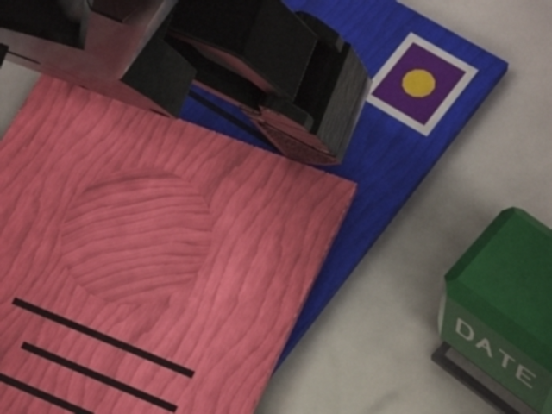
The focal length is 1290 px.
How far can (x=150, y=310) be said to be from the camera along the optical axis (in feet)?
1.330

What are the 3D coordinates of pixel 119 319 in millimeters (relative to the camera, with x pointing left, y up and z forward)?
(49, -35, 405)

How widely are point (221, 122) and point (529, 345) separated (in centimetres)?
14.8

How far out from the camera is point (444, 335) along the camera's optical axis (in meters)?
0.375

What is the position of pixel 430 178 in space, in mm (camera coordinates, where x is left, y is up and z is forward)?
(-52, 9, 433)

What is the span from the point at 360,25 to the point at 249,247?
96 millimetres

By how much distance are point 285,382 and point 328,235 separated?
4.9cm

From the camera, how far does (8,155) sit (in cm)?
43.4

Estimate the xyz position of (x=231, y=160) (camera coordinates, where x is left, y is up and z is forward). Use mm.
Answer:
(15, 15, 428)

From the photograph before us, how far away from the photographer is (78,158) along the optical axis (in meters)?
0.432

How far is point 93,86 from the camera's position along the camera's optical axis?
0.308 meters

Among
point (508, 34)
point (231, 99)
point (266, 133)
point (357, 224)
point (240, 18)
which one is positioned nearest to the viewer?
point (240, 18)

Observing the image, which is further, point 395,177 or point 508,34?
point 508,34

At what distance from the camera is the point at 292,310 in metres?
0.403

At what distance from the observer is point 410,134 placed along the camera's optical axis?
0.434 m

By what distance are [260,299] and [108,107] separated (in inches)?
3.52

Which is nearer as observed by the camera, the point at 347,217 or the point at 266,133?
the point at 266,133

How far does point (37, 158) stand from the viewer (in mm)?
433

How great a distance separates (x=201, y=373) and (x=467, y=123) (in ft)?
0.418

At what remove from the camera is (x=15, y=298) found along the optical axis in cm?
41.0

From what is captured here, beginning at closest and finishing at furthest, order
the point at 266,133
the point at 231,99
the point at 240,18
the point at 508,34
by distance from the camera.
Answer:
the point at 240,18 < the point at 231,99 < the point at 266,133 < the point at 508,34

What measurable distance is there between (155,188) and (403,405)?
10.6 centimetres

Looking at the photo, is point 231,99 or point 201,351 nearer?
point 231,99
